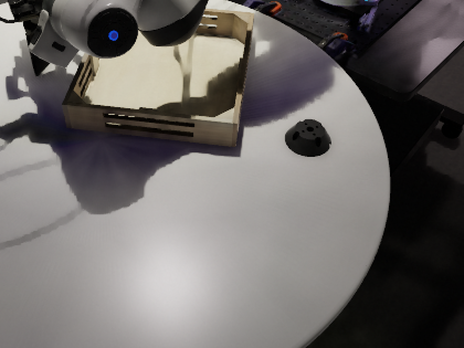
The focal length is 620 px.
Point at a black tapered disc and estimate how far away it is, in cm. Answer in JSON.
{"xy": [299, 146], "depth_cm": 97.5}
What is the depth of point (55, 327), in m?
0.782
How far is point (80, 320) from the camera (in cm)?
78.8
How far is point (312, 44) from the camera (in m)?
1.168
